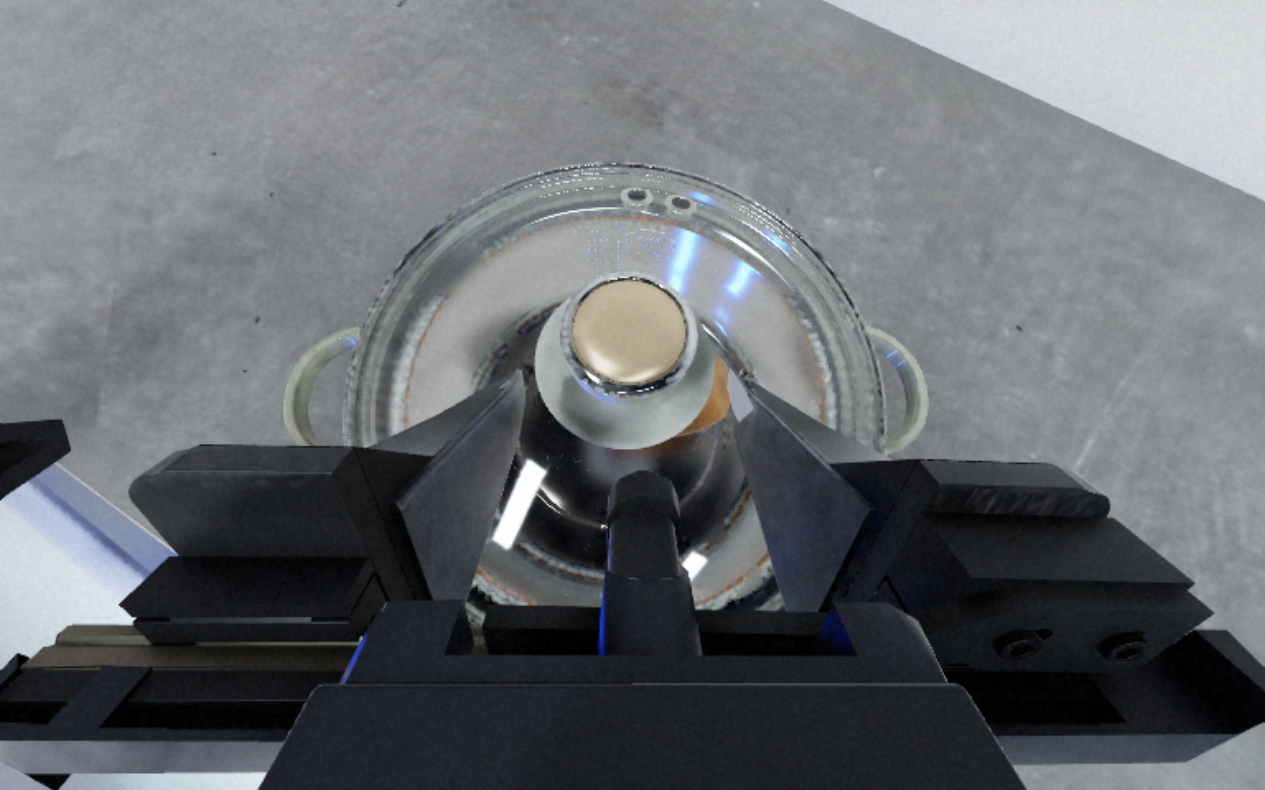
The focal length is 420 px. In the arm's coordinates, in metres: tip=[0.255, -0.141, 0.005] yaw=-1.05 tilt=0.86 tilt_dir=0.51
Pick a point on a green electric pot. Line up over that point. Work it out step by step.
Green electric pot: at (303, 438)
Where the gripper would land: (626, 402)
Offset right in the image: about -0.142 m
Offset up in the image: about -0.008 m
Image right, in the arm's axes = (cos(yaw), sin(yaw)) = (cos(-1.05), sin(-1.05)) = (0.498, -0.867)
Image up, in the arm's axes = (-sin(yaw), cos(yaw)) = (0.867, 0.498)
Move = offset right * image right + offset up * image up = -0.142 * (0.498, -0.867) + (-0.008) * (0.867, 0.498) = (-0.078, 0.119) m
Goal = tip + move = (0.255, -0.141) + (-0.078, 0.119) = (0.177, -0.022) m
Length of the move = sqrt((-0.078)^2 + 0.119^2) = 0.142 m
Lined up to begin with (within 0.02 m)? 0.142 >= 0.02, so no
